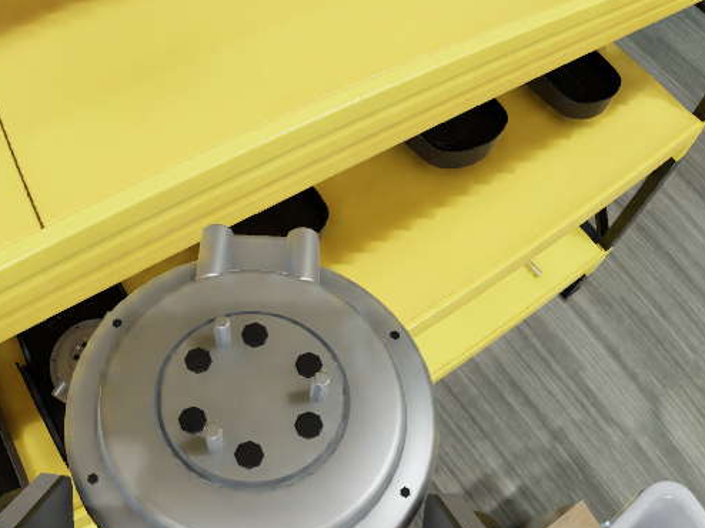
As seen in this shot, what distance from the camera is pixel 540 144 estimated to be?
32.68 inches

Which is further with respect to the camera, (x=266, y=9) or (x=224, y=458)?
(x=266, y=9)

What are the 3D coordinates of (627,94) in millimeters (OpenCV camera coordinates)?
(451, -266, 913)

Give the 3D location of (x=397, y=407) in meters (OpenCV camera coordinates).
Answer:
(0.011, 0.034, 0.144)

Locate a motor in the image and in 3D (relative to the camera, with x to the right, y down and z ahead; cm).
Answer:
(227, 485), at (-2.7, 4.9, 12.8)

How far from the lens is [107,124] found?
0.249 metres

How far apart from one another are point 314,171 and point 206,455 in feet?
0.613

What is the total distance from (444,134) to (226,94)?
576 millimetres

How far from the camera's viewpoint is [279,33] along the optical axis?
28.9cm

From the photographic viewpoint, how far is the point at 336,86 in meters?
0.274

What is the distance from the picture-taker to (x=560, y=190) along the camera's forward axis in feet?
2.600

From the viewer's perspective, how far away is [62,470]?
21.46 inches

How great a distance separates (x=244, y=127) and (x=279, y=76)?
35 mm

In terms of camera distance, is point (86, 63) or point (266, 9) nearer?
point (86, 63)

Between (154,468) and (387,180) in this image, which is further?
(387,180)

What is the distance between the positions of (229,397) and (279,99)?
16.6cm

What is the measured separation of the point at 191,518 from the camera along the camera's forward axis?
4.79 inches

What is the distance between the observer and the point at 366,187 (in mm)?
758
